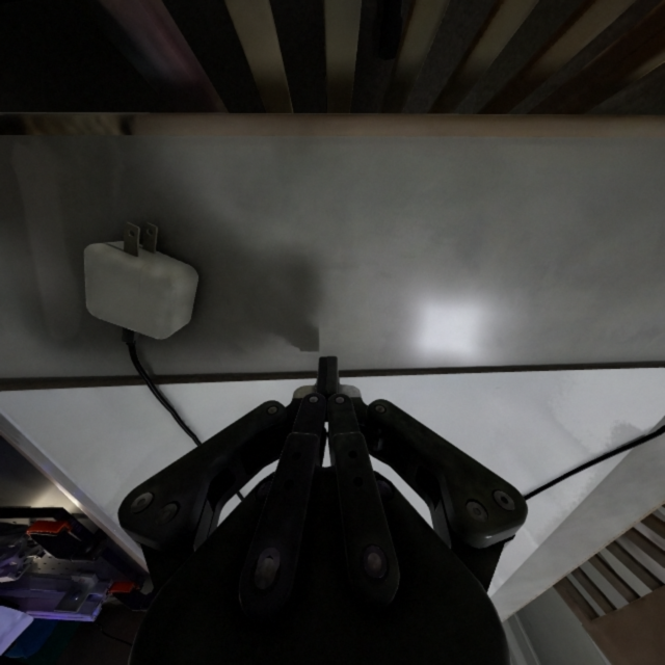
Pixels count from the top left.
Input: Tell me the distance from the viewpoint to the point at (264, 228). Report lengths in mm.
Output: Approx. 128 millimeters.
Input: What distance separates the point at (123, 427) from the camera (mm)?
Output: Approx. 193 millimeters.
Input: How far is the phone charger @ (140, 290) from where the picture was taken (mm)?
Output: Approx. 115 millimeters.
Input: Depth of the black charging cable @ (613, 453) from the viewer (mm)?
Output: Approx. 217 millimeters.
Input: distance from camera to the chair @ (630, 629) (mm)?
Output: Approx. 375 millimeters.
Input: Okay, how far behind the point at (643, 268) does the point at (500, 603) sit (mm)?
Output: Approx. 332 millimeters.
